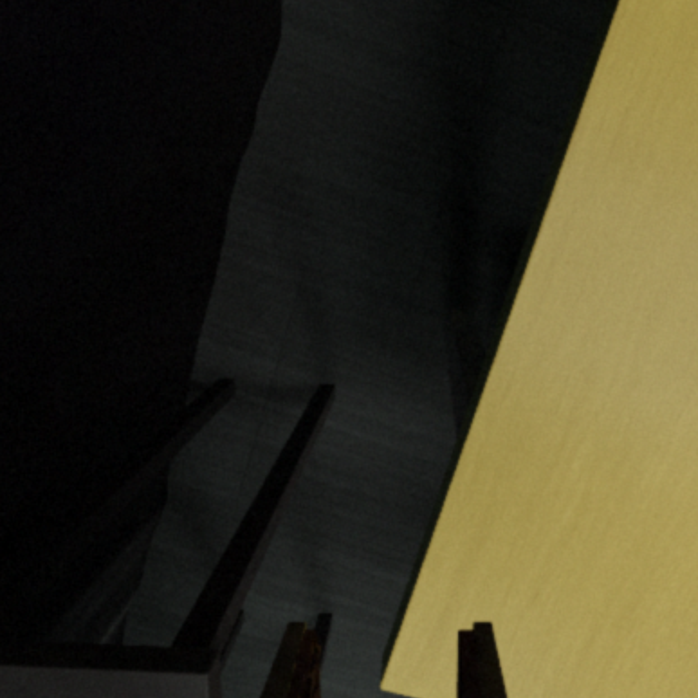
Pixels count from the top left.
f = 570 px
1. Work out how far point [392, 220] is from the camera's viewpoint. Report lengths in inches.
The camera is 39.3 in from point [392, 220].
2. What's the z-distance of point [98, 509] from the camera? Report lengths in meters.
Around 0.665 m.
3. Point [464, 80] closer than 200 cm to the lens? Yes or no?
Yes
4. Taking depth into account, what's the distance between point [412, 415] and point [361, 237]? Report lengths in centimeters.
I'd say 34.9 cm.
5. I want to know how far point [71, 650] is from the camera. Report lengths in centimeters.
About 44.4 cm.
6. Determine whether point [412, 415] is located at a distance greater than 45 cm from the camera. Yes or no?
Yes
